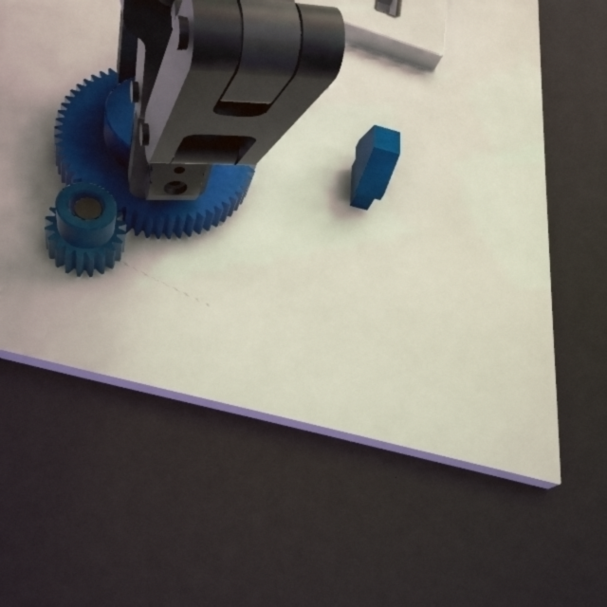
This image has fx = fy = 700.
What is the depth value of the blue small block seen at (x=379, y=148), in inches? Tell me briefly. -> The blue small block seen at (x=379, y=148) sits about 8.7 inches away.
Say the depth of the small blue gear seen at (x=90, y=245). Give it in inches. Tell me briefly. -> 7.6 inches from the camera.
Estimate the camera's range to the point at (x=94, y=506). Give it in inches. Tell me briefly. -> It's roughly 7.1 inches from the lens.
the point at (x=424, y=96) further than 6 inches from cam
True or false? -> true
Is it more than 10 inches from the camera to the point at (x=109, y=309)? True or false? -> false
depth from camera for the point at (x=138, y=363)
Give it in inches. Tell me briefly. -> Maybe 7.6 inches.
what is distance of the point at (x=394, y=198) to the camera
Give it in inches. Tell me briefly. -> I'd estimate 9.8 inches.
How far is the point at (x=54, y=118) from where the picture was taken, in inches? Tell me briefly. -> 8.8 inches, roughly.
